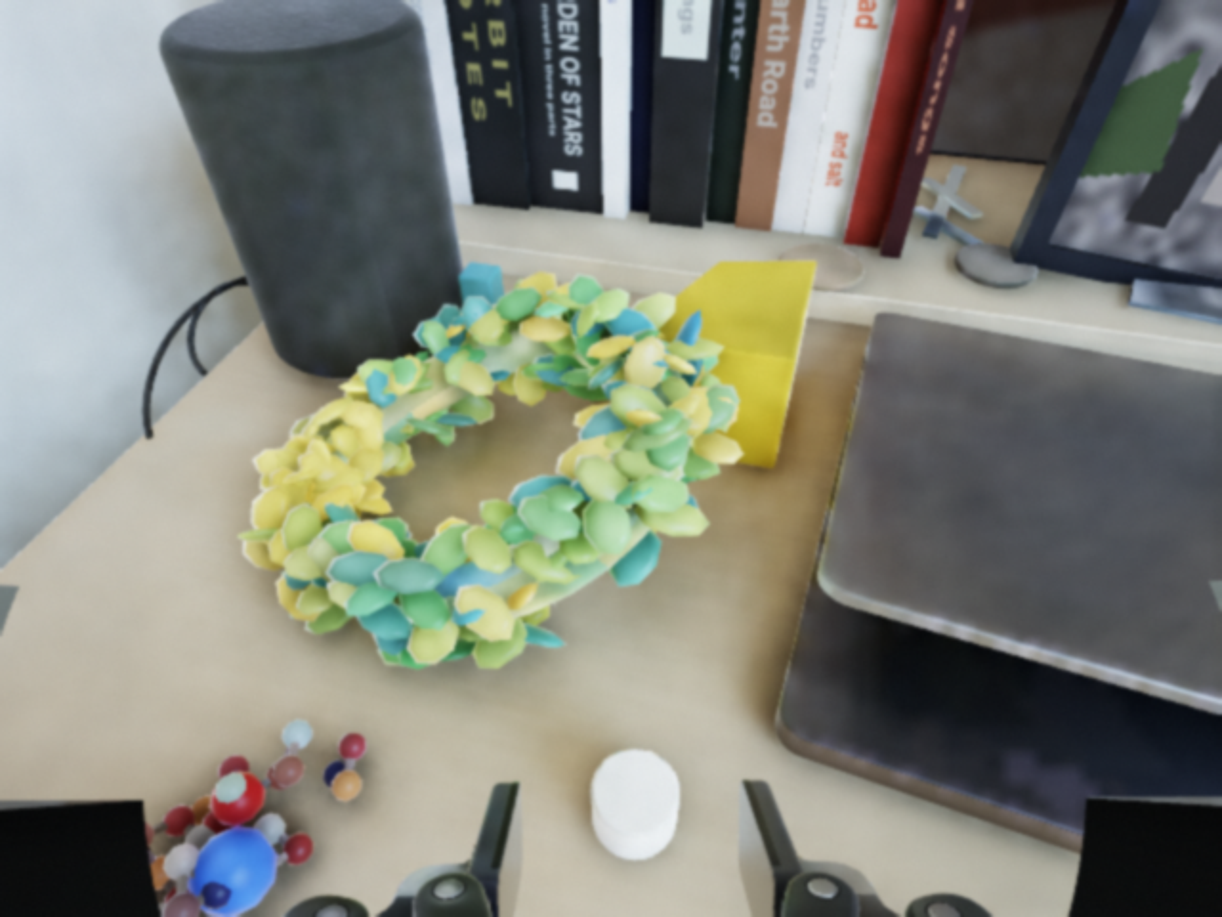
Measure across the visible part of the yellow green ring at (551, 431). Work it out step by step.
Actual span ≈ 18.4 cm
Edge pixels: (310, 632), (699, 309)
Apparent span = √((699 - 310)² + (632 - 309)²) = 506 px
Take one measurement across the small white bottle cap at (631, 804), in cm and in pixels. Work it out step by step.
Actual span ≈ 2.5 cm
Edge pixels: (591, 804), (679, 804)
Apparent span = 679 - 591 = 88 px
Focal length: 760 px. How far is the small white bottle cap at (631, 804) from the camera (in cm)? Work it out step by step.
Depth = focal length × actual span / apparent span = 760 × 2.5 / 88 = 21.6 cm
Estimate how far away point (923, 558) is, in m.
0.215
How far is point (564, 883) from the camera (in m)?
0.221
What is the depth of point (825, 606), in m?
0.274
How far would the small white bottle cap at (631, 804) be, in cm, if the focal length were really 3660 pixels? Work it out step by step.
Depth = focal length × actual span / apparent span = 3660 × 2.5 / 88 = 104.0 cm
